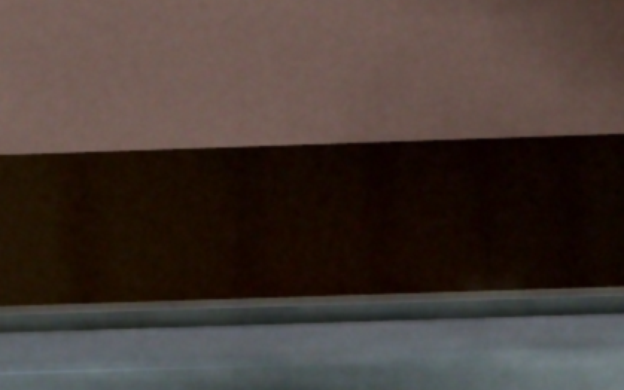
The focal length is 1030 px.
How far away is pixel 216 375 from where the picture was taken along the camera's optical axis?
8.0 centimetres

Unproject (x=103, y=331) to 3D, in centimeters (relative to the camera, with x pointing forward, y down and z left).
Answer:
(8.1, 1.1, 1.6)

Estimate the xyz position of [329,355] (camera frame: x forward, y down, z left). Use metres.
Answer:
(0.079, 0.012, -0.001)

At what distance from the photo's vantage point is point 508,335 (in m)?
0.079

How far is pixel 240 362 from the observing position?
0.260 ft

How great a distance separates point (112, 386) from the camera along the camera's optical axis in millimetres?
80

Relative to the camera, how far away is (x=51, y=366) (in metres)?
0.080

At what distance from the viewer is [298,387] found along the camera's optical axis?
0.080 meters

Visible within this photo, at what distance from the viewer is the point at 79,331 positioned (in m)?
0.081

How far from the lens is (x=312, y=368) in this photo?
3.11 inches

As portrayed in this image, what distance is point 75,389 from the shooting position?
0.080 m

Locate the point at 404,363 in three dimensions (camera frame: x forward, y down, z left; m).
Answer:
(0.079, 0.013, -0.007)
